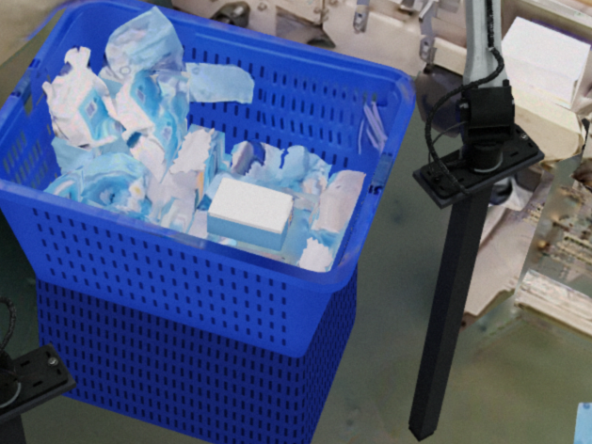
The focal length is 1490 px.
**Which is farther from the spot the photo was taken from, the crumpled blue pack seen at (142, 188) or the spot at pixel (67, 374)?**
The crumpled blue pack seen at (142, 188)

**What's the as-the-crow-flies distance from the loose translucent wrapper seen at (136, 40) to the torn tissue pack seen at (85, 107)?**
16 cm

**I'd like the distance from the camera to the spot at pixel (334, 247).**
279 cm

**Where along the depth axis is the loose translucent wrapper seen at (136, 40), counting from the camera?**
280 cm

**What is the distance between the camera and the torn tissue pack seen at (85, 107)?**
277 cm

